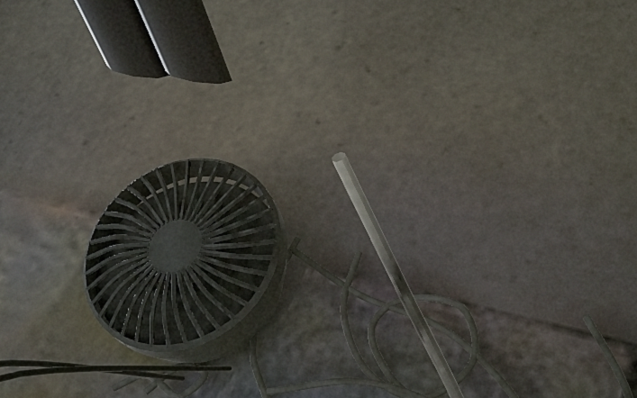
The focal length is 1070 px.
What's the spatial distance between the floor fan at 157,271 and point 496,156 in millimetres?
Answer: 372
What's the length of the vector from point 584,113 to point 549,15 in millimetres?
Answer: 150
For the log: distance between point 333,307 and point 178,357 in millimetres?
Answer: 160
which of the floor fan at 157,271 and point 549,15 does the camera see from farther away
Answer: point 549,15
